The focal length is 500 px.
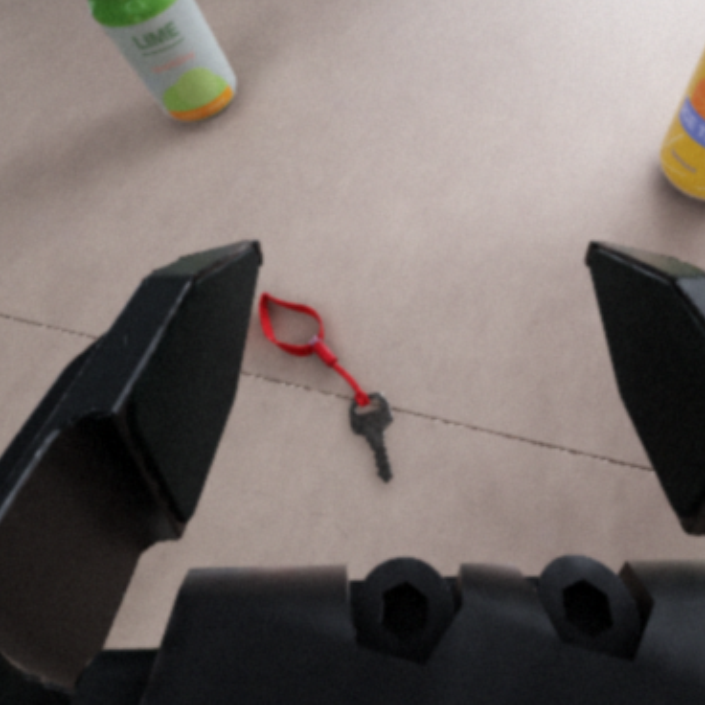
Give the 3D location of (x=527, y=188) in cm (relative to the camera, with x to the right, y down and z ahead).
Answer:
(12.3, -11.5, 31.3)

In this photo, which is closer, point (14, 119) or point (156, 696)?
point (156, 696)

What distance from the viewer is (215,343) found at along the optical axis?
0.085m

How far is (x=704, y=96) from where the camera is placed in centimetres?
22.1

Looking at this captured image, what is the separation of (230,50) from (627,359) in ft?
1.551

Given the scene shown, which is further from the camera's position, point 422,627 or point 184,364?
point 184,364

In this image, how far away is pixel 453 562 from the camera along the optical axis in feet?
0.857

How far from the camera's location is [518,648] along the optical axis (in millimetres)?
26

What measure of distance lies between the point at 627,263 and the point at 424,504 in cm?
21.0

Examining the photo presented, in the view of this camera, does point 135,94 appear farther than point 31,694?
Yes

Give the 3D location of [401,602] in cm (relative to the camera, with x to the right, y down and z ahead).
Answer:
(0.3, 1.4, 3.1)

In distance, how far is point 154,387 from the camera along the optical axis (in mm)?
67

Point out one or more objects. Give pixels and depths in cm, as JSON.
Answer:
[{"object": "red keychain", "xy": [366, 422], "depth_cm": 29.1}]

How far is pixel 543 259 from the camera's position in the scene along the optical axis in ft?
0.969

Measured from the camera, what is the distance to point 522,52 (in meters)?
0.353

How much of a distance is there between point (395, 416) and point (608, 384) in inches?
4.69

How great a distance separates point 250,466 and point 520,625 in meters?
0.285

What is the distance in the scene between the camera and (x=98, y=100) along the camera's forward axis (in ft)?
1.455
